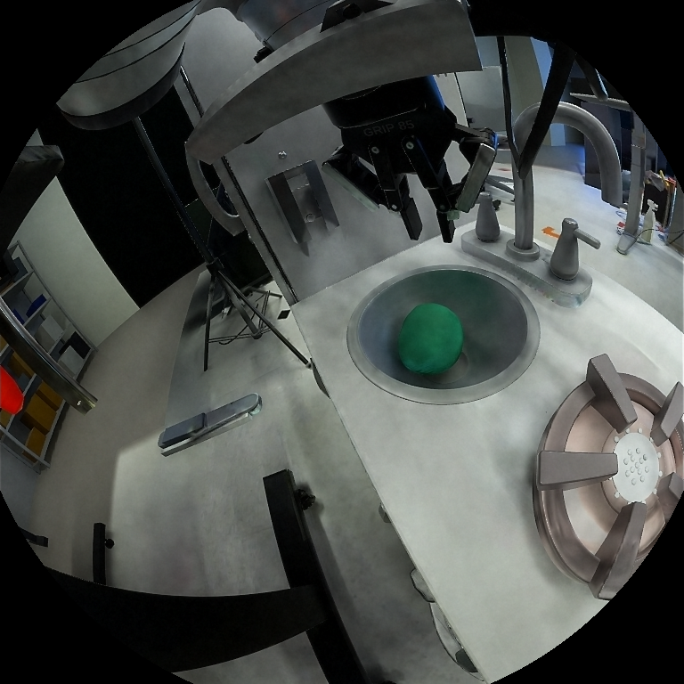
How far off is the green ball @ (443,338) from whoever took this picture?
19.7 cm
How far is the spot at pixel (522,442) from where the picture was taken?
11.2 cm
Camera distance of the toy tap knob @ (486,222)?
21.9 cm
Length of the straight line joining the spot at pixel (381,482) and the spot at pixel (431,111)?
21.4 cm
